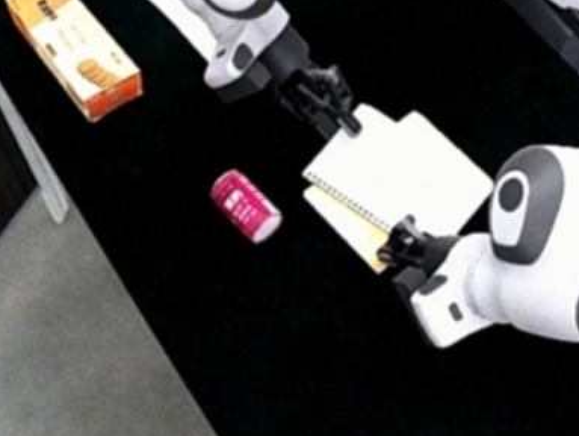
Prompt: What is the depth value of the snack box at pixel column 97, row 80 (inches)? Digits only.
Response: 42.1

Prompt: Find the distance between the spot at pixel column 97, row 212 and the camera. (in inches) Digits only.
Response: 40.7

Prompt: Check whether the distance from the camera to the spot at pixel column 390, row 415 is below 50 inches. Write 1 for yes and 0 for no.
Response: 1

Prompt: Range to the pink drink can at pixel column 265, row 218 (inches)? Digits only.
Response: 38.7

